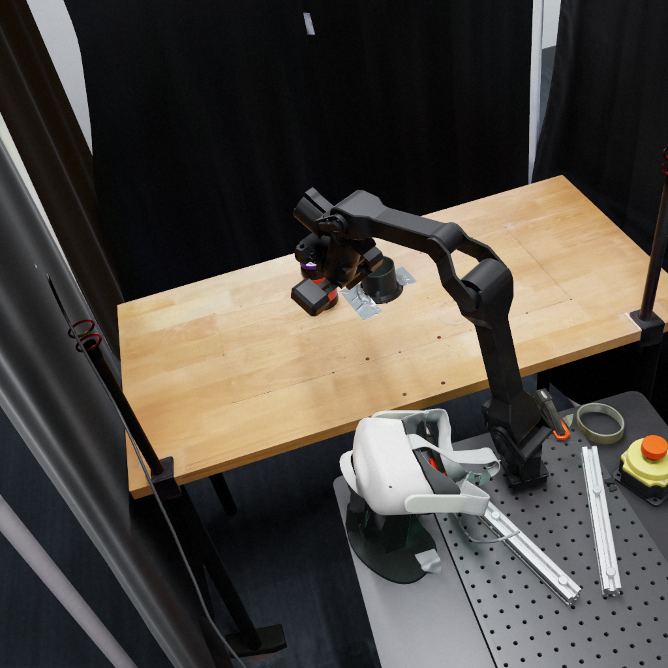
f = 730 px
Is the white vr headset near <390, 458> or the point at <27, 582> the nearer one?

The white vr headset near <390, 458>.

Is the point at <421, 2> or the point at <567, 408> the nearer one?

The point at <421, 2>.

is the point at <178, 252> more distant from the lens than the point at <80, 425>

Yes.

